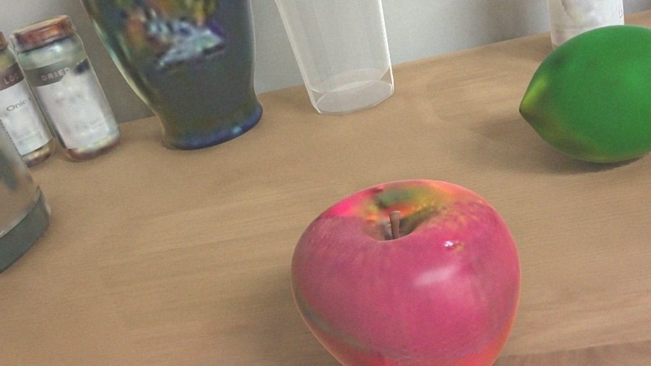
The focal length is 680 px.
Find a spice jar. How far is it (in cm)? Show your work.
Pixel: (75, 104)
Edges: (37, 21), (96, 157)
Span in pixels = √((96 - 37)² + (157 - 21)²) = 148 px
Physical span ≈ 11.3 cm
Distance from the camera = focal length · physical span / span in pixels = 680 · 11.3 / 148 = 51.9 cm
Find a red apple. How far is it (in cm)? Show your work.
Pixel: (426, 308)
Edges: (290, 272), (521, 272)
Span in pixels = 521 - 290 = 231 px
Physical span ≈ 7.4 cm
Distance from the camera = focal length · physical span / span in pixels = 680 · 7.4 / 231 = 21.8 cm
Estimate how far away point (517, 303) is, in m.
0.220
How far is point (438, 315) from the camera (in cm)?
19.9
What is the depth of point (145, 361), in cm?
30.3
